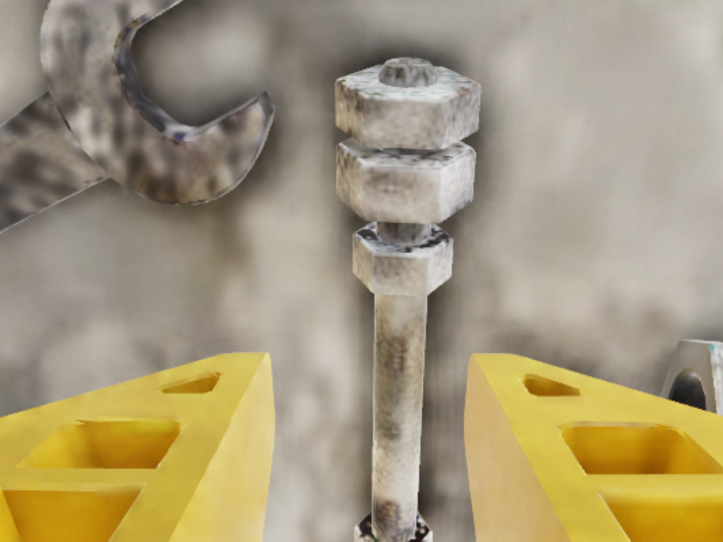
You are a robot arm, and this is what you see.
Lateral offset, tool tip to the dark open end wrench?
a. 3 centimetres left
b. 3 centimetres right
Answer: a. 3 centimetres left
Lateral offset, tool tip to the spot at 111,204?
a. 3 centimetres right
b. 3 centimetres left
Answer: b. 3 centimetres left
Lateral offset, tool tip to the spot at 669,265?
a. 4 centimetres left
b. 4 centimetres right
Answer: b. 4 centimetres right
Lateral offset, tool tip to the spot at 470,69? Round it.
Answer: 1 centimetre right
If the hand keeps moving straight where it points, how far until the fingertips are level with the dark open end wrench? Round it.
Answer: 1 centimetre
